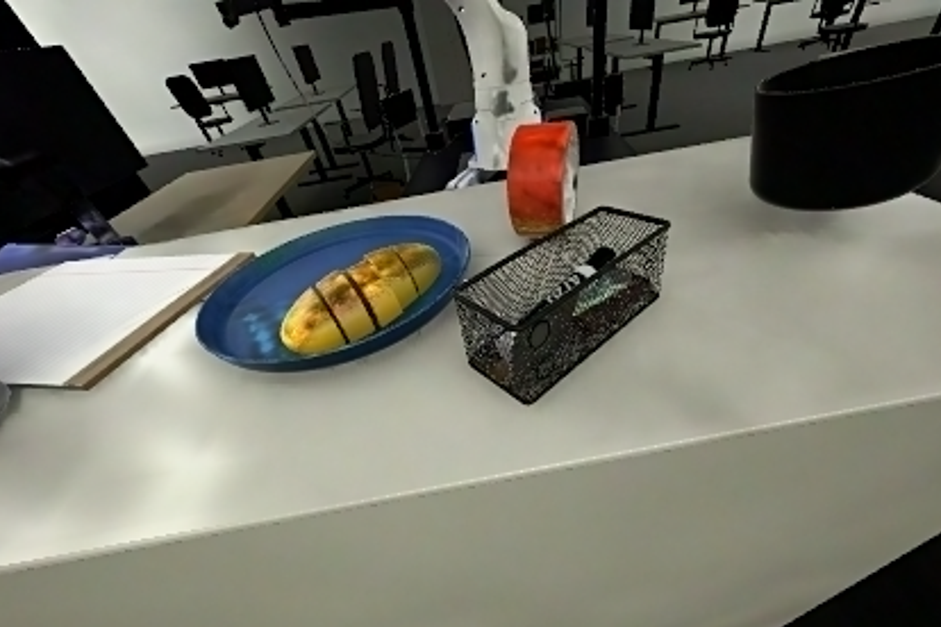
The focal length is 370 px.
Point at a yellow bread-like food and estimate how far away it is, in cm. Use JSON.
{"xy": [387, 282], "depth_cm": 29.9}
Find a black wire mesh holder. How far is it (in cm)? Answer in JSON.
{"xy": [639, 307], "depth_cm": 28.2}
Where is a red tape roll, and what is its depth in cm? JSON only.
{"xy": [546, 185], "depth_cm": 31.7}
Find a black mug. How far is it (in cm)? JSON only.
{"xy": [860, 112], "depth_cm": 23.5}
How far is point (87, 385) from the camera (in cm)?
29.7
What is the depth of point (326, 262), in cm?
40.5
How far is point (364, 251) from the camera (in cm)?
41.3
